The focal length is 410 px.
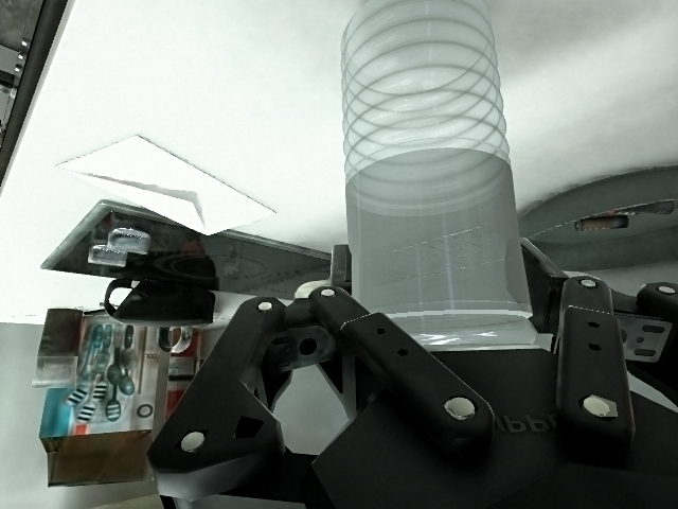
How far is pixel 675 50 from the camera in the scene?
0.719 ft

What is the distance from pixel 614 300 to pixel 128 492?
59.49 inches

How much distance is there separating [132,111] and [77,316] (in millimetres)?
857

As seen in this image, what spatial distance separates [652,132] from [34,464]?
148.4cm

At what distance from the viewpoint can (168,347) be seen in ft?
3.523

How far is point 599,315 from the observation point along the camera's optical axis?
0.323 ft

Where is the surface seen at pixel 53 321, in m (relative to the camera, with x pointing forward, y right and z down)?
(0.903, -0.633, 0.149)

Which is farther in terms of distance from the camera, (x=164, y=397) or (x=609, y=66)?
(x=164, y=397)

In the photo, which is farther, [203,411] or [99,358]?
[99,358]

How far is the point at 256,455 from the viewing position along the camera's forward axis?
73 mm

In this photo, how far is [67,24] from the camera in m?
0.193

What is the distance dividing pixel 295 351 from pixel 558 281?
3.36 inches

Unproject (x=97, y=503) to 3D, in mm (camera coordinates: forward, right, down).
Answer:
(1183, -700, 722)

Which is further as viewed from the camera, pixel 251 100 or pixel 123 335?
pixel 123 335

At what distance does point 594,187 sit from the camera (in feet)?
1.183

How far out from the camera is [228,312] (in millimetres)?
1048

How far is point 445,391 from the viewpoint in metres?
0.078
